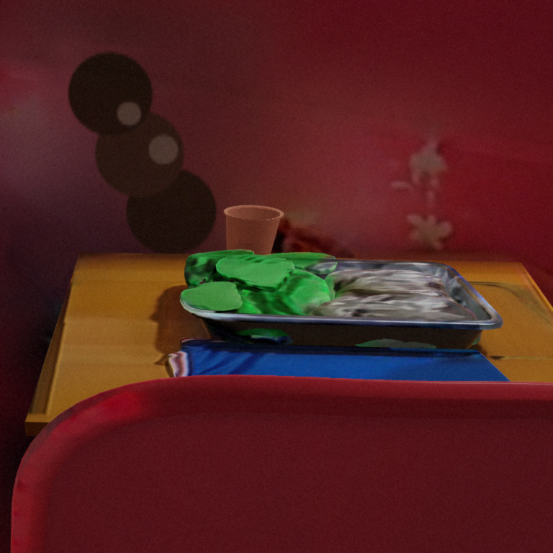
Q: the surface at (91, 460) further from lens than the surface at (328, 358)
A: No.
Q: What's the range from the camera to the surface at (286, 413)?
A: 0.753 meters.
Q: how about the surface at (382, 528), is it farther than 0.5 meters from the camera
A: Yes.
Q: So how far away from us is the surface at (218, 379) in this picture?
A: 0.742 meters.
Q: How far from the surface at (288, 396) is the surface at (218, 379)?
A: 0.043 meters.
